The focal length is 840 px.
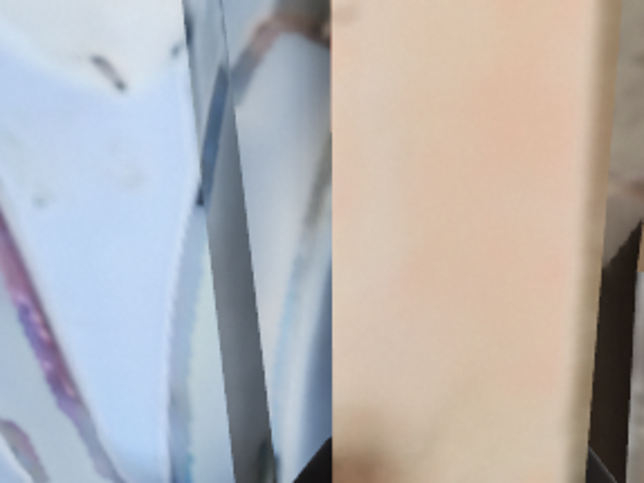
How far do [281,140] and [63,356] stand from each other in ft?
0.26

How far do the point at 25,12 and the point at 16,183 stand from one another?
40mm

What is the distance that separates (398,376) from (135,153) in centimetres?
12.0

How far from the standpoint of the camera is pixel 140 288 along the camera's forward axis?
0.664ft

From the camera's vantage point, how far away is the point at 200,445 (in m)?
0.21

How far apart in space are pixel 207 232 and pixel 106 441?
0.208 feet

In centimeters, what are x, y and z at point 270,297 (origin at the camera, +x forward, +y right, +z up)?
(19.9, -1.1, -1.2)

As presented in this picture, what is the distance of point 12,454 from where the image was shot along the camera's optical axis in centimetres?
23.4

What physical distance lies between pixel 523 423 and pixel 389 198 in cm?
2.7

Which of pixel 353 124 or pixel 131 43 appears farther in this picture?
pixel 131 43

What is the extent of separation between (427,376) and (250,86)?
0.365ft

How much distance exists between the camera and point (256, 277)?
0.653 feet

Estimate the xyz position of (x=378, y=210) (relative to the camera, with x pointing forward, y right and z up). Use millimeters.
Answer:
(80, 5, 3)

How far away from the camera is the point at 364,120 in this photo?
7.7cm

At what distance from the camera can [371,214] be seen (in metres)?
0.08

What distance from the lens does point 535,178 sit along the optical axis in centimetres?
7.6

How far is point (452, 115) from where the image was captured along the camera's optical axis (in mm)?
75

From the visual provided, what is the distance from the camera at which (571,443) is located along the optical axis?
86mm

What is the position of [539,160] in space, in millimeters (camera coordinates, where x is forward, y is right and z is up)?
(76, 20, 7)

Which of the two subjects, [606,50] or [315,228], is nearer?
[606,50]
